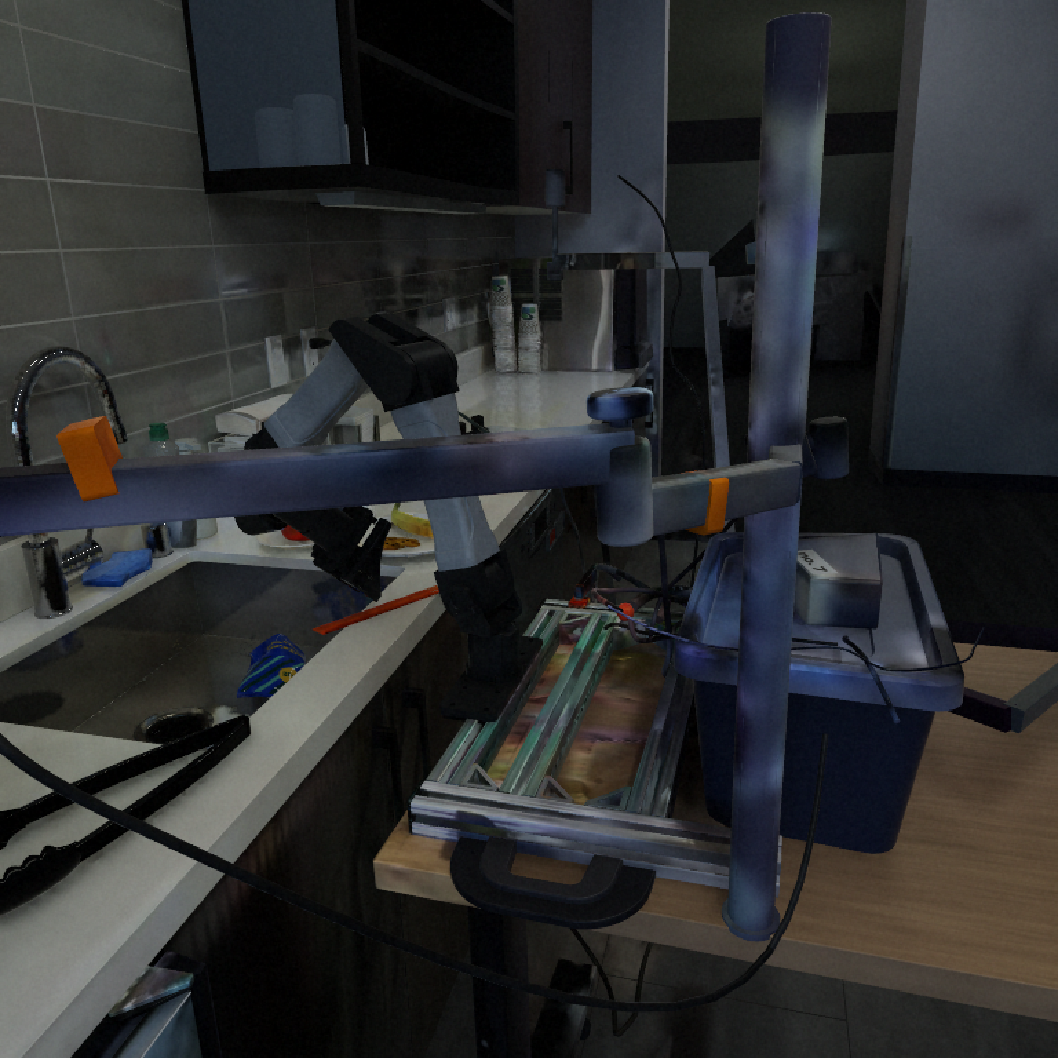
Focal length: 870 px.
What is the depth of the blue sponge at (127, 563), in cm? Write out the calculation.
Actual span ~ 11.8 cm
Endpoints: (90, 586), (150, 549)
Apparent span = sqrt((150 - 90)**2 + (586 - 549)**2) = 70 px
Distance = focal length * actual span / apparent span = 870 * 11.8 / 70 = 146.7 cm
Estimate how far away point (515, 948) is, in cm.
115.5
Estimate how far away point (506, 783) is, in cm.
85.9
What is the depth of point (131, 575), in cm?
142.2
